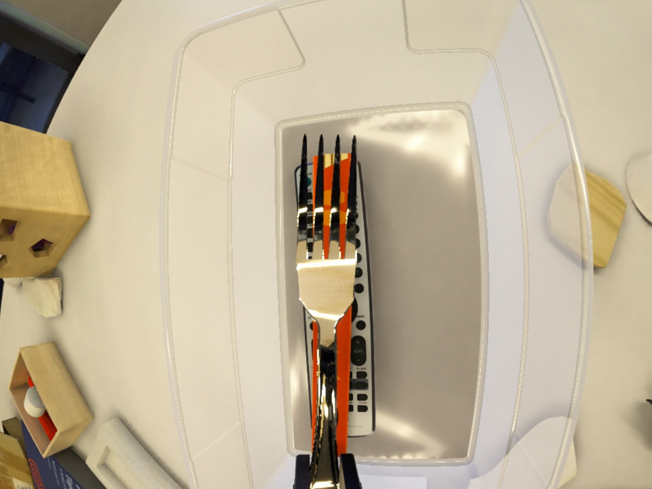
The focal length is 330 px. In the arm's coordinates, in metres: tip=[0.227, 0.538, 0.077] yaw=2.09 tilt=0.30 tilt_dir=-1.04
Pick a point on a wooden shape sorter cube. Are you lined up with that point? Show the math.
Wooden shape sorter cube: pixel (3, 184)
Going straight down, the gripper lands at: (355, 399)
Offset right in the image ≈ -0.335 m
Offset up in the image ≈ 0.176 m
Image right, in the arm's axes = (cos(yaw), sin(yaw)) = (cos(2.09), sin(2.09)) = (-0.496, 0.868)
Image up, in the arm's axes = (-sin(yaw), cos(yaw)) = (-0.868, -0.496)
Move = offset right * image right + offset up * image up = -0.335 * (-0.496, 0.868) + 0.176 * (-0.868, -0.496) = (0.013, -0.378) m
New position = tip + move = (0.227, 0.538) + (0.013, -0.378) = (0.240, 0.160) m
Distance to move = sqrt(0.013^2 + (-0.378)^2) = 0.378 m
Lined up (within 0.02 m)? 0.378 >= 0.02, so no
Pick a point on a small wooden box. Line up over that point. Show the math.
Small wooden box: pixel (53, 379)
Going straight down, the gripper lands at: (355, 399)
Offset right in the image ≈ -0.396 m
Offset up in the image ≈ -0.065 m, ignoring height (the point only appears above the landing spot because of the viewpoint)
Image right, in the arm's axes = (cos(yaw), sin(yaw)) = (cos(2.09), sin(2.09)) = (-0.496, 0.868)
Image up, in the arm's axes = (-sin(yaw), cos(yaw)) = (-0.868, -0.496)
Move = offset right * image right + offset up * image up = -0.396 * (-0.496, 0.868) + (-0.065) * (-0.868, -0.496) = (0.253, -0.311) m
New position = tip + move = (0.227, 0.538) + (0.253, -0.311) = (0.480, 0.227) m
Distance to move = sqrt(0.253^2 + (-0.311)^2) = 0.401 m
Lined up before the move (within 0.02 m)? 0.401 >= 0.02, so no
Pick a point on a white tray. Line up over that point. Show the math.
White tray: pixel (142, 481)
Going straight down, the gripper lands at: (355, 399)
Offset right in the image ≈ -0.237 m
Offset up in the image ≈ -0.159 m
Image right, in the arm's axes = (cos(yaw), sin(yaw)) = (cos(2.09), sin(2.09)) = (-0.496, 0.868)
Image up, in the arm's axes = (-sin(yaw), cos(yaw)) = (-0.868, -0.496)
Move = offset right * image right + offset up * image up = -0.237 * (-0.496, 0.868) + (-0.159) * (-0.868, -0.496) = (0.256, -0.127) m
New position = tip + move = (0.227, 0.538) + (0.256, -0.127) = (0.483, 0.411) m
Distance to move = sqrt(0.256^2 + (-0.127)^2) = 0.286 m
Lined up before the move (within 0.02 m)? 0.286 >= 0.02, so no
